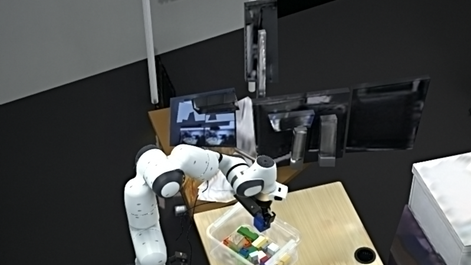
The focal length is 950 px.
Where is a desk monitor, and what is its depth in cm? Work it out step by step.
Location: (211, 121)
Opposite edges: (169, 118), (235, 118)
Size in pixels = 235 - 169 = 66 px
Physical size ≈ 28.9 cm
Depth = focal length · physical size / size in pixels = 950 · 28.9 / 66 = 416.0 cm
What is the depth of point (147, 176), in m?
3.25
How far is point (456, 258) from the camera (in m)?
3.94
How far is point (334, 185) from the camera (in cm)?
422.1
